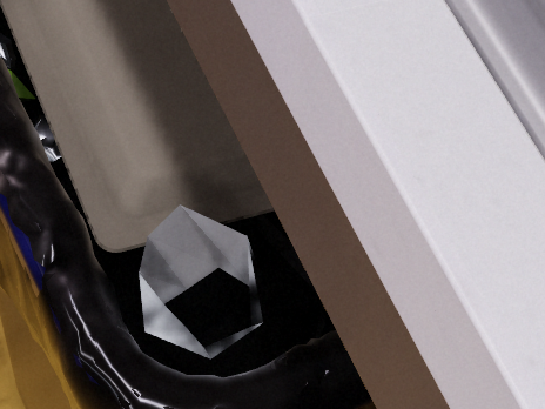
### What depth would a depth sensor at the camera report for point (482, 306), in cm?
31.7cm.

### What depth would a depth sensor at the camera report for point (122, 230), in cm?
81.6cm.

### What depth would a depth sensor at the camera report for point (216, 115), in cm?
84.7cm.

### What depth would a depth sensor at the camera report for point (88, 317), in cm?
71.5cm.

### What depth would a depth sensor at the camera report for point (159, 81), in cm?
85.4cm.

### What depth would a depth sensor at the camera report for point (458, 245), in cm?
32.7cm.

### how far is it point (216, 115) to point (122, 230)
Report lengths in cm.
9.2cm.

